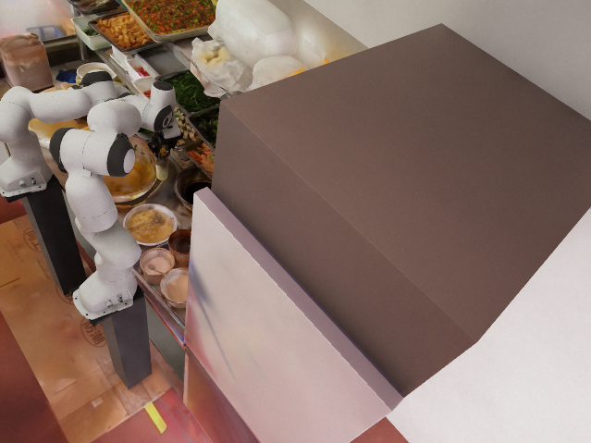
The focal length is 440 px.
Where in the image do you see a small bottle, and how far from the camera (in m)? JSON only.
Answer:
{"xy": [160, 172], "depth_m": 1.851}

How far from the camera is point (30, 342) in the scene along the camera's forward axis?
2.34 metres

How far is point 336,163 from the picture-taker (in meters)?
0.81

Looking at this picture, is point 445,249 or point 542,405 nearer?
point 445,249

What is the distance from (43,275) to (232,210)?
209.3 cm

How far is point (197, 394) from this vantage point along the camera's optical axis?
1893mm

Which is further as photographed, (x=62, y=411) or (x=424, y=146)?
(x=62, y=411)

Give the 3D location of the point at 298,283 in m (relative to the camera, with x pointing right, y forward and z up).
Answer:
(0.006, 0.926, -0.130)

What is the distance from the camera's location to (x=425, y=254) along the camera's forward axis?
0.72m

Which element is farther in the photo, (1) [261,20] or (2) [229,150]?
(1) [261,20]

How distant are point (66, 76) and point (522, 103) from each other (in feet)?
7.63

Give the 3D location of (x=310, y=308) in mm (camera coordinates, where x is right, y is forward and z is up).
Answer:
(30, 884, -174)

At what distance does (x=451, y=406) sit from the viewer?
2.04m

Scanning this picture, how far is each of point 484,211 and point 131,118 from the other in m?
0.97

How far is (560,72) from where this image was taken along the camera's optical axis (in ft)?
3.69

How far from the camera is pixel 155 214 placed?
198.9cm

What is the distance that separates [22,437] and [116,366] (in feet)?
1.63

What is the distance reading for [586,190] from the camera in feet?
3.03
